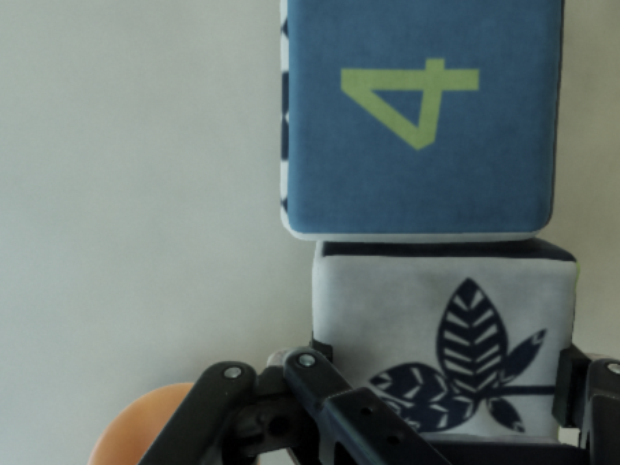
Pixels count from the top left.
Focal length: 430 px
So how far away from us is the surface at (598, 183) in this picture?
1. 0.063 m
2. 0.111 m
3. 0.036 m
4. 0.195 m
4. 0.195 m
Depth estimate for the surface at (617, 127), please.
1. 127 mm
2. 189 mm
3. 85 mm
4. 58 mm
2. 189 mm
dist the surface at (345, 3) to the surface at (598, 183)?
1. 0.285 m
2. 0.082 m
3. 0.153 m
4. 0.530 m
3. 0.153 m
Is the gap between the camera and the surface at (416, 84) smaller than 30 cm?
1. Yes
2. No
1. Yes
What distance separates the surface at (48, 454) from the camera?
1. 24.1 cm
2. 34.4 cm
1. 24.1 cm
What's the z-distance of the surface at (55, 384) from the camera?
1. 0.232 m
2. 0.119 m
1. 0.232 m
